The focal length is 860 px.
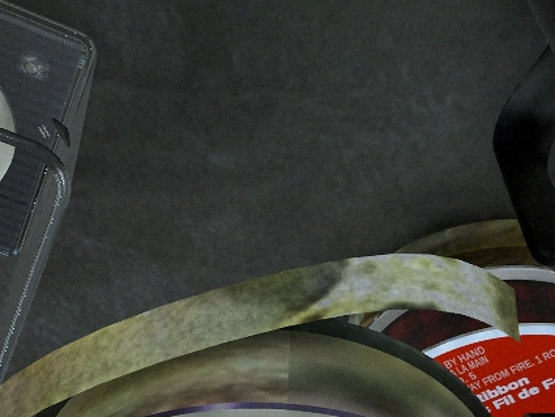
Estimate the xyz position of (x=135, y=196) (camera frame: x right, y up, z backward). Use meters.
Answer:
(-0.042, 0.004, -0.259)

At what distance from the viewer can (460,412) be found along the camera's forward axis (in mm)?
129

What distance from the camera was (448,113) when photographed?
23.8cm

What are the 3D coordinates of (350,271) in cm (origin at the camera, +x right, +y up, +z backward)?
(1.0, -0.9, -11.8)

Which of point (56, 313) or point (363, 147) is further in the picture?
point (56, 313)

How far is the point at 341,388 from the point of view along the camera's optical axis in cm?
11.7

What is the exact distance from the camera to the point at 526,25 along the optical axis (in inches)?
8.77

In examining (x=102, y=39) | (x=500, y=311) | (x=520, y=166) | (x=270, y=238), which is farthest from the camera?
(x=270, y=238)

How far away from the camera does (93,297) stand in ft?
0.914

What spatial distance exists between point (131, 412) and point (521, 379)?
0.139 metres

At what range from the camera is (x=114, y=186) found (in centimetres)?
25.7

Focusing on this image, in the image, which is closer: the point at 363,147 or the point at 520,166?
the point at 520,166

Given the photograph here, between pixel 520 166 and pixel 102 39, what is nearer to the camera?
pixel 520 166

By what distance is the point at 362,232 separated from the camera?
0.259m

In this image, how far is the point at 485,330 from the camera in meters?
0.220

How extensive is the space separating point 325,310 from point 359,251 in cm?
15.1

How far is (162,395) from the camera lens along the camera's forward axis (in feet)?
0.388

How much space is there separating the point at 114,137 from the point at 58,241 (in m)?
0.041

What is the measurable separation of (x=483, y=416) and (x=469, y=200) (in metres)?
0.125

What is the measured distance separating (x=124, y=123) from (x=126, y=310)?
6.8cm

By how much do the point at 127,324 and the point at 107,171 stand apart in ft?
0.438

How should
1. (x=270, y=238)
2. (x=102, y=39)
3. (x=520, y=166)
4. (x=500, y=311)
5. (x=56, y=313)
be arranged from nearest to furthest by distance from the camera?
1. (x=500, y=311)
2. (x=520, y=166)
3. (x=102, y=39)
4. (x=270, y=238)
5. (x=56, y=313)

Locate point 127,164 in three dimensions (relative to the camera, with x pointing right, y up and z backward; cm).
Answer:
(-4.3, 1.3, -25.1)
